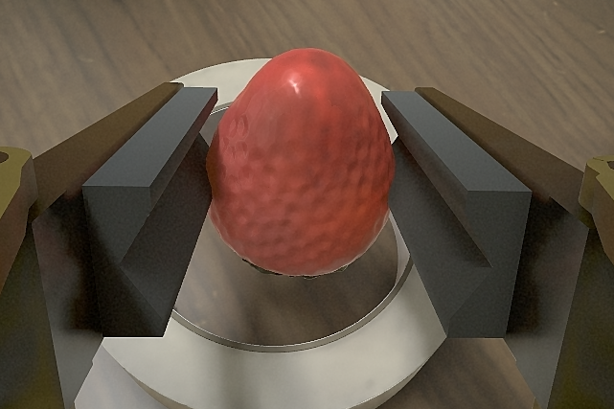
Estimate the distance from the camera to the red strawberry seen at (291, 176).
[1] 0.103 m [2] 0.047 m [3] 0.069 m [4] 0.032 m
[1] 0.103 m

How wide does the red strawberry seen at (291, 176) measure?
[1] 0.042 m [2] 0.024 m
[1] 0.042 m

